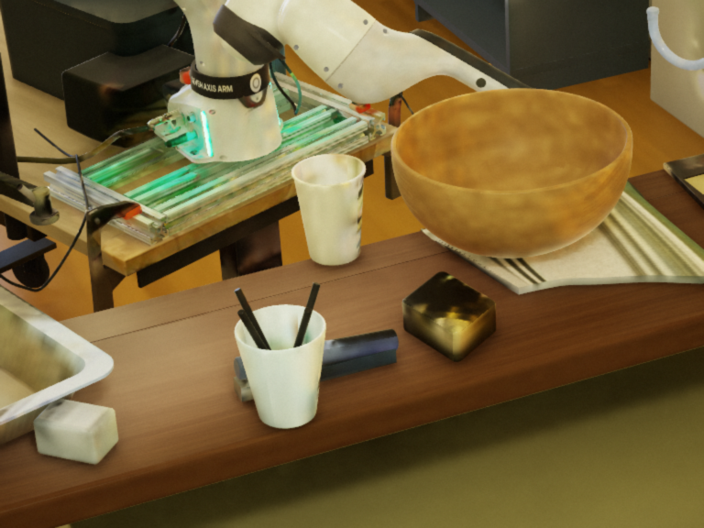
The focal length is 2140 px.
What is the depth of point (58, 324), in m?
2.315
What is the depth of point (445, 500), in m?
2.351
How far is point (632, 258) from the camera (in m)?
2.463
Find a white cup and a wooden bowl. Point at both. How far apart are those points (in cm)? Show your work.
White cup: pixel (336, 226), depth ≈ 248.7 cm
Wooden bowl: pixel (455, 156), depth ≈ 259.6 cm
Difference in the image plane ≈ 16.7 cm
Depth difference = 259.6 - 248.7 = 10.9 cm
Total distance = √(difference in the image plane² + depth difference²) = √(16.7² + 10.9²) = 19.9 cm
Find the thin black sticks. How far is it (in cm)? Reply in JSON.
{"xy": [256, 329], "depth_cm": 220.4}
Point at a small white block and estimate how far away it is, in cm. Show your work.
Pixel: (71, 426)
Opposite edges: (33, 422), (118, 439)
Apparent size = √((118 - 33)² + (439 - 422)²) = 87 px
Real size ≈ 8.9 cm
Depth = focal length · real size / apparent size = 2140 · 8.9 / 87 = 218.9 cm
